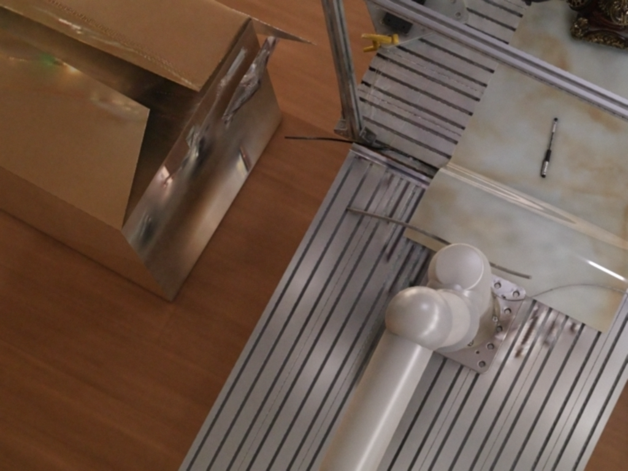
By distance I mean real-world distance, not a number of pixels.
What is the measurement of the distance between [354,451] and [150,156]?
1287 mm

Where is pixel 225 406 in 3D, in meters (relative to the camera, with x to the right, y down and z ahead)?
(-0.200, 0.385, 3.781)

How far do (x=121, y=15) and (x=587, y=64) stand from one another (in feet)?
3.734

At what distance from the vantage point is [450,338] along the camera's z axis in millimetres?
3160

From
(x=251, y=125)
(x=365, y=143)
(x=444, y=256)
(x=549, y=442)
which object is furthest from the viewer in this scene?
(x=251, y=125)

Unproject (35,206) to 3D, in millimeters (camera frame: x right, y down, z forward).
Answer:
(-727, -76, 4391)

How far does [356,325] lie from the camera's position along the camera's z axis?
149.82 inches

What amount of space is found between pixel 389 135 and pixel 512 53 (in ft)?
3.137

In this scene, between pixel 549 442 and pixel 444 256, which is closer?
pixel 444 256

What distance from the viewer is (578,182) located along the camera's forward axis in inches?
154.18

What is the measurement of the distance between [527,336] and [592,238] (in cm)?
27.2

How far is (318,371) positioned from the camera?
379.5cm

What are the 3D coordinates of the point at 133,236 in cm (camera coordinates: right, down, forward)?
(-44.3, 0.2, 411.8)

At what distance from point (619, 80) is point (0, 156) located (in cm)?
150.4

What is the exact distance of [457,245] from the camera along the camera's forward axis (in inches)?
135.04

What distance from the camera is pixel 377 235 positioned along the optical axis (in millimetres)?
3861

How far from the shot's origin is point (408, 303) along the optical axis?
3.008 metres

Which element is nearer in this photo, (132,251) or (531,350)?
(531,350)

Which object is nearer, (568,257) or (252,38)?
(568,257)

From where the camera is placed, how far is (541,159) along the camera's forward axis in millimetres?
3941

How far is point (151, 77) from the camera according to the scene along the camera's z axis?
412.0 centimetres

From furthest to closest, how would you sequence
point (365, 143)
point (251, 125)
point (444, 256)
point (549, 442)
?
1. point (251, 125)
2. point (365, 143)
3. point (549, 442)
4. point (444, 256)

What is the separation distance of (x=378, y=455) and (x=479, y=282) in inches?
20.98
